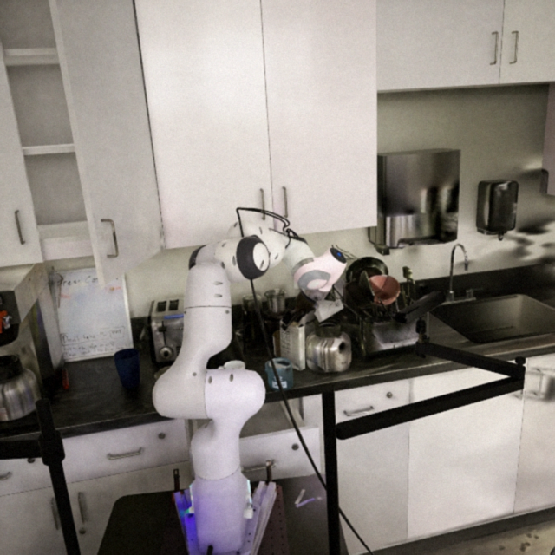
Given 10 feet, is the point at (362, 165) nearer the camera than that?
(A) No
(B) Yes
B
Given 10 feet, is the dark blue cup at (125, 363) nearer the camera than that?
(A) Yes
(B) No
A
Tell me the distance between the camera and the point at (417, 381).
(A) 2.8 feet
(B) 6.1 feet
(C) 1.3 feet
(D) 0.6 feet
B
